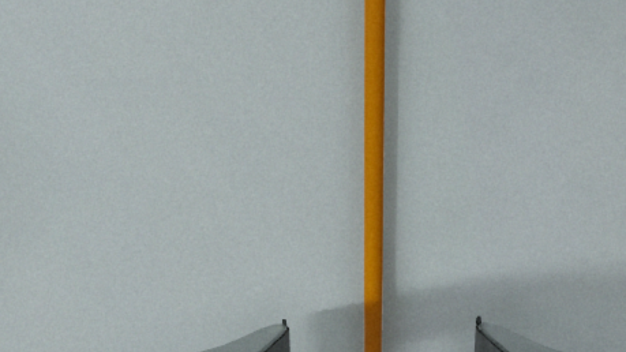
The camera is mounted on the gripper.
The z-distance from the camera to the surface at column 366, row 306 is 9 inches.
